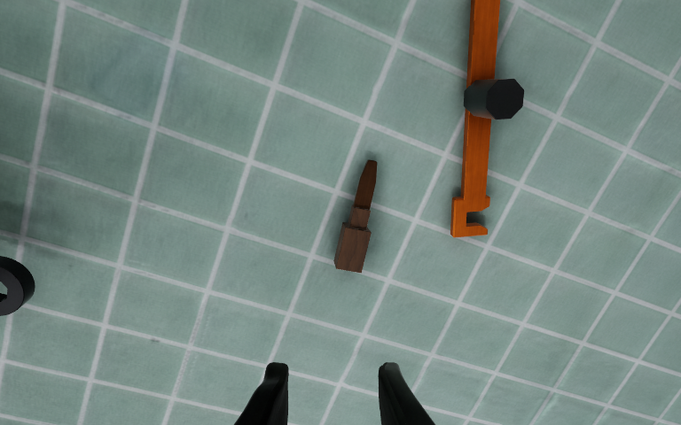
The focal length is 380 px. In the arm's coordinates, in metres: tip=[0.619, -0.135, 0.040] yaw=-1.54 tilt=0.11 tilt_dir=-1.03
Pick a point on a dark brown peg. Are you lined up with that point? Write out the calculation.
Dark brown peg: pixel (350, 249)
Spot straight below the gripper: (322, 263)
Error right in the image ≈ 0.013 m
Error up in the image ≈ 0.014 m
Image right, in the arm's axes = (cos(yaw), sin(yaw)) = (cos(-1.54), sin(-1.54)) = (0.031, -1.000)
Image up, in the arm's axes = (-sin(yaw), cos(yaw)) = (1.000, 0.031)
Move = error right × image right + error up × image up = 0.013 × (0.031, -1.000) + 0.014 × (1.000, 0.031) = (0.014, -0.013) m
Target = tip + move = (0.619, -0.135) + (0.014, -0.013) = (0.633, -0.148) m
Distance to move = √(0.014² + (-0.013)²) = 0.019 m
Lined up (within 0.02 m)? 0.019 < 0.02, so yes
